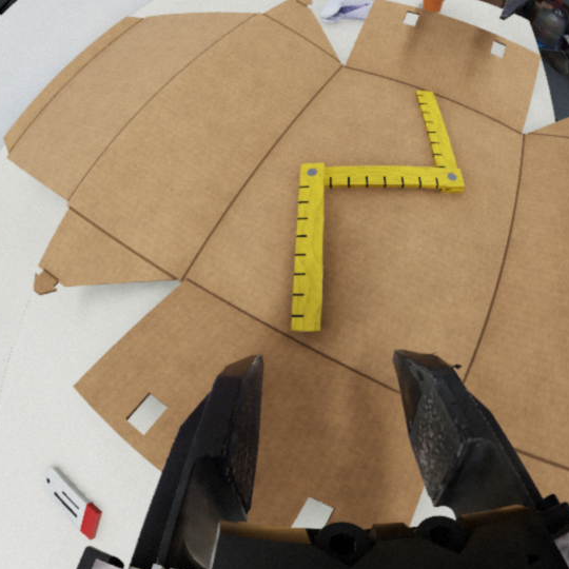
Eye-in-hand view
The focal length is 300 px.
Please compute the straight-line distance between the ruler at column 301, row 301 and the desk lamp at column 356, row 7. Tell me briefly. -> Somewhere around 373 millimetres.
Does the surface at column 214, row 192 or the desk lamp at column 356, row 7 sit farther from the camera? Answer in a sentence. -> I'd go with the desk lamp at column 356, row 7.
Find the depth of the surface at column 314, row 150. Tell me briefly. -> Depth: 208 millimetres.
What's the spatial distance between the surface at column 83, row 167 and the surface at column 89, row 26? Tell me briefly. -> Roughly 588 millimetres.
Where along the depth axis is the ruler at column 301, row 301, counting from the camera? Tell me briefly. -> About 166 millimetres from the camera.
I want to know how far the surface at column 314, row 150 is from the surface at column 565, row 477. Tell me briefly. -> Just about 261 millimetres.
